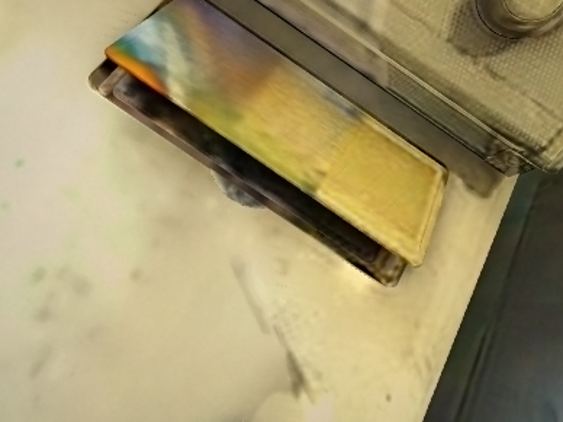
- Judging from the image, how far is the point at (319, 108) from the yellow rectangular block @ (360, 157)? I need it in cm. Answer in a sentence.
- As the crow flies, the point at (319, 108) to the yellow rectangular block @ (360, 157) is 4 centimetres.
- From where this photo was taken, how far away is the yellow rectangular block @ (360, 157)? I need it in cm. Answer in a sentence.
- The camera's distance to the yellow rectangular block @ (360, 157) comes out to 28 centimetres.
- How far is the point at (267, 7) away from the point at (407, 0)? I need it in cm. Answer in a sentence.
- The direct distance between the point at (267, 7) and the point at (407, 0) works out to 10 centimetres.
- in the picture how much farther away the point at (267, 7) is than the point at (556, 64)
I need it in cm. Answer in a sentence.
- From the camera, the point at (267, 7) is more distant than the point at (556, 64) by 6 centimetres.
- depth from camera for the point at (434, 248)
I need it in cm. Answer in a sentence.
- The distance from the camera to the point at (434, 248) is 29 centimetres.
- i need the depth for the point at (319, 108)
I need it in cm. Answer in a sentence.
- Looking through the camera, the point at (319, 108) is about 28 centimetres away.
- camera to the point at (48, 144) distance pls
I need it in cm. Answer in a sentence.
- The point at (48, 144) lies at roughly 26 centimetres from the camera.
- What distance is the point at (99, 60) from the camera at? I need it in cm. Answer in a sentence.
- The depth of the point at (99, 60) is 27 centimetres.
